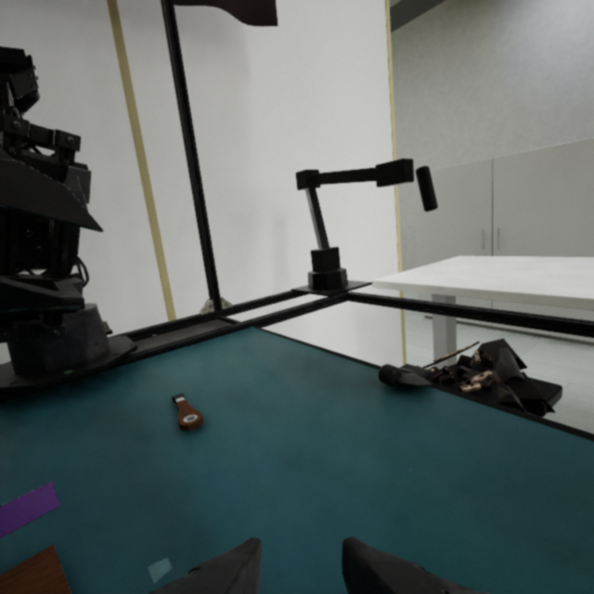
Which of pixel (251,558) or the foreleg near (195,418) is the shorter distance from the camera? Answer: Pixel (251,558).
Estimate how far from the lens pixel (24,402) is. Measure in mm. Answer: 494 millimetres.
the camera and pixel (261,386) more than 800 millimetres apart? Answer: No.
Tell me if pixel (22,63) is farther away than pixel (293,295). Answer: No.
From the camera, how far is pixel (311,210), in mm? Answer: 993 millimetres.
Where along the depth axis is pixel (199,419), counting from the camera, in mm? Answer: 382 millimetres.
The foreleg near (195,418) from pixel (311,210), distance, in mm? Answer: 727 millimetres.
